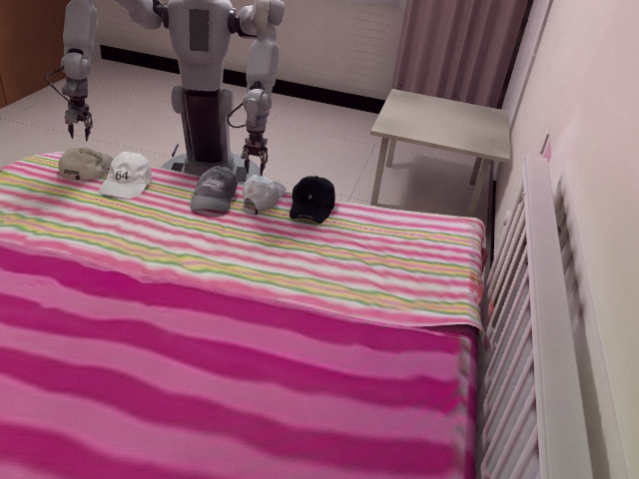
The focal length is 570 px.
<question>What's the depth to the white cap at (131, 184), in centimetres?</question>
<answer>229 cm</answer>
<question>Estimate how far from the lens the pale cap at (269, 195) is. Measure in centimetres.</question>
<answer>225 cm</answer>
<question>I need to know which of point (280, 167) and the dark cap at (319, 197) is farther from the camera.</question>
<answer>point (280, 167)</answer>
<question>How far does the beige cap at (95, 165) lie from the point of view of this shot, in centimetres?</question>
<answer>233 cm</answer>
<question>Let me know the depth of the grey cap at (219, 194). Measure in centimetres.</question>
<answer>226 cm</answer>
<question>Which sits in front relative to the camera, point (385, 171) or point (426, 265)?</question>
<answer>point (426, 265)</answer>
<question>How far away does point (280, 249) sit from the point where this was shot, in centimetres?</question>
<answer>203 cm</answer>
